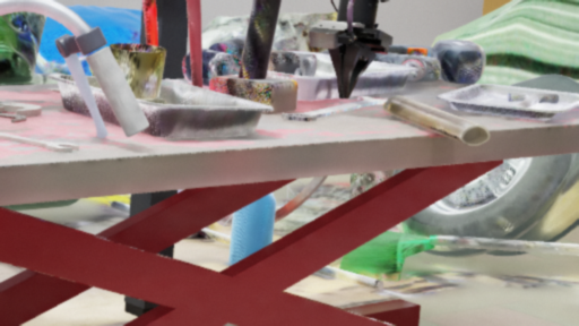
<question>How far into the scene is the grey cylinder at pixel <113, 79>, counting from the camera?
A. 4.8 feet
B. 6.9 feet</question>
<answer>B</answer>
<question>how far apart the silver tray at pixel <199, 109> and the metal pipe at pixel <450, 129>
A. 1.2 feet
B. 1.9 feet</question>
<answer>A</answer>
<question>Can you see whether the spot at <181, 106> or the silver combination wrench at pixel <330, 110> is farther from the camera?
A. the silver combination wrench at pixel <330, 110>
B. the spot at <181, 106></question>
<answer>A</answer>
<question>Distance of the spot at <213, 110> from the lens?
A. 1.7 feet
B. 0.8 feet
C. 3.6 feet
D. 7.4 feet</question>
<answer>D</answer>
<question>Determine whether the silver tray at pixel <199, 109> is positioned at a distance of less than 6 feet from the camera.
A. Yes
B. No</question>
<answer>B</answer>
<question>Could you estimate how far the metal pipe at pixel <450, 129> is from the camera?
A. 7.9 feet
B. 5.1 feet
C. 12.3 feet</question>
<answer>A</answer>
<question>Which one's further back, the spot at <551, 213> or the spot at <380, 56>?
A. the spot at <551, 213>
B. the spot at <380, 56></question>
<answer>A</answer>
